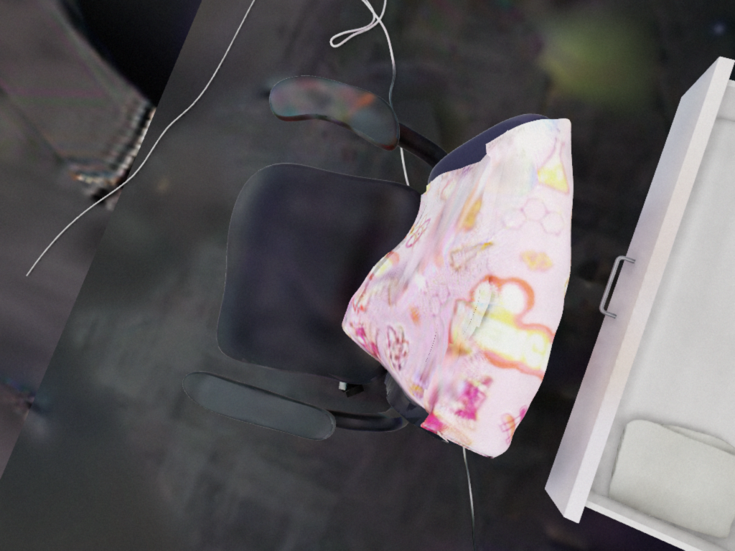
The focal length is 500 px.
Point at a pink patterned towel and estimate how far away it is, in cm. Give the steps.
Pixel: (472, 265)
Endpoints: (415, 401), (560, 119)
Size in the image = sqrt((560 - 415)**2 + (401 - 119)**2) = 317 px
Physical size ~ 40.5 cm
Distance from the camera = focal length * physical size / size in the image = 500 * 40.5 / 317 = 63.9 cm
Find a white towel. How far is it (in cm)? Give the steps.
Pixel: (661, 475)
Endpoints: (665, 520), (690, 429)
Size in the image = sqrt((690 - 665)**2 + (520 - 429)**2) = 94 px
Physical size ~ 15.5 cm
Distance from the camera = focal length * physical size / size in the image = 500 * 15.5 / 94 = 82.4 cm
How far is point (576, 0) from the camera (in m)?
1.681
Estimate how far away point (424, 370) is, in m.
0.689
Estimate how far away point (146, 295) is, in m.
1.798
